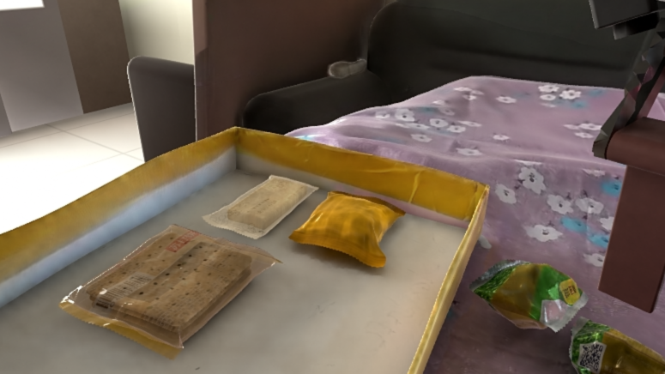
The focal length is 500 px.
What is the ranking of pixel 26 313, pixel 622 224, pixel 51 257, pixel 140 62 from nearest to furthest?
pixel 622 224 < pixel 26 313 < pixel 51 257 < pixel 140 62

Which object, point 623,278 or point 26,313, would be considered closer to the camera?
point 623,278

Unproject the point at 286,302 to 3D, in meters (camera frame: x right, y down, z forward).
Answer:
(-0.027, 0.067, 0.293)

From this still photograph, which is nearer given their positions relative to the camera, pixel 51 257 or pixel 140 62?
pixel 51 257

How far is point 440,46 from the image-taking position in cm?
165.9

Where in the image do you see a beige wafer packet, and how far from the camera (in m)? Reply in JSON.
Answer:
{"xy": [257, 211], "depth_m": 0.361}

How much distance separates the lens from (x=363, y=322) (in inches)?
11.06

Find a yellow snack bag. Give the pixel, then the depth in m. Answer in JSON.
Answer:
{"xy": [363, 235], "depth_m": 0.330}

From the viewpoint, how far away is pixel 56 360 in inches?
9.77

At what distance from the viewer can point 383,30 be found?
1760mm

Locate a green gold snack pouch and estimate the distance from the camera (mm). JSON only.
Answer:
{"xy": [611, 370], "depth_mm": 236}

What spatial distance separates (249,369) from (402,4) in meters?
1.70

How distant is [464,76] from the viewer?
1.65m

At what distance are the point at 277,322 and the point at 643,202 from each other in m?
0.19

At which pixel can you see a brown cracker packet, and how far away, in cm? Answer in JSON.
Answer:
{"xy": [183, 299], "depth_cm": 26.5}

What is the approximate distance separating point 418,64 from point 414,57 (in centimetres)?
3.0

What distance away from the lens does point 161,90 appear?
5.996 feet

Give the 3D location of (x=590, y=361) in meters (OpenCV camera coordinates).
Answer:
(0.128, 0.087, 0.242)

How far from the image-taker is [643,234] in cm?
17.8

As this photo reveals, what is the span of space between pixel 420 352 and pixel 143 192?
235 mm

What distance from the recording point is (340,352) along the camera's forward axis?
0.852ft
